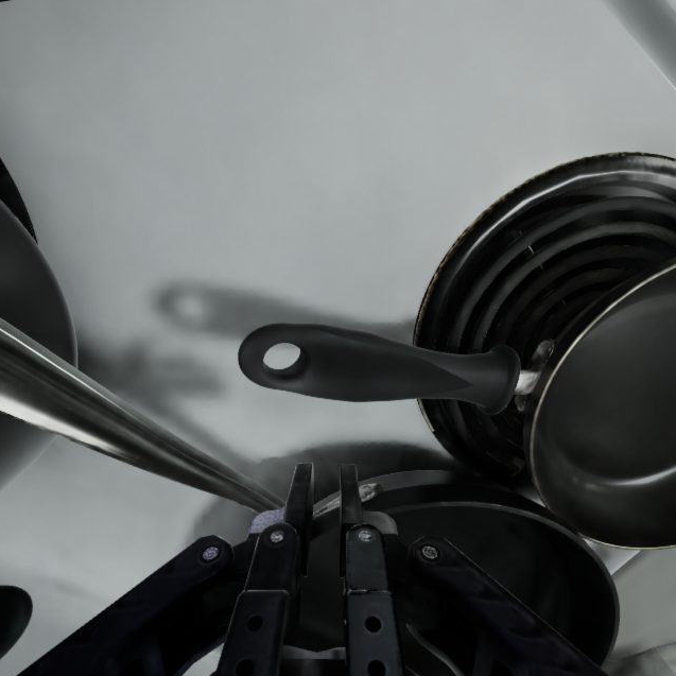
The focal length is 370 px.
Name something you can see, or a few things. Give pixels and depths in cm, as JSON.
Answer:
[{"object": "small black frying pan", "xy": [620, 462], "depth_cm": 26.5}]

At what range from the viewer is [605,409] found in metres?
0.249

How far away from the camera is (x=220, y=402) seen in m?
0.249

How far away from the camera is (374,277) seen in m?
0.227

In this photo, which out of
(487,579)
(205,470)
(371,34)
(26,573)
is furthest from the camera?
(26,573)

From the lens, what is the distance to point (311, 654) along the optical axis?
8.2 cm

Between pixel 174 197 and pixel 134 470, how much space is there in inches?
7.49

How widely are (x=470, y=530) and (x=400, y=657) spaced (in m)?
0.233

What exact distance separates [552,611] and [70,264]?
0.432 metres

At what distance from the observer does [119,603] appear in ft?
0.294

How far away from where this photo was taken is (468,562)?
0.101m

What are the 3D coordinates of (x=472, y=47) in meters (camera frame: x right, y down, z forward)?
(0.070, -0.151, 0.191)

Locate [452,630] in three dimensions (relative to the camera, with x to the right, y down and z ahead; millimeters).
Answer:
(33, 84, 105)

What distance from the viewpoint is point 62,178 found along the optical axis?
0.200m

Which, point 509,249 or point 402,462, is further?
point 402,462

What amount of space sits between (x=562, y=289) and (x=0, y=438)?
0.979 feet

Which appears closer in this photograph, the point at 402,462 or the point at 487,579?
the point at 487,579

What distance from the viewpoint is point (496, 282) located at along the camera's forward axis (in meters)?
0.271
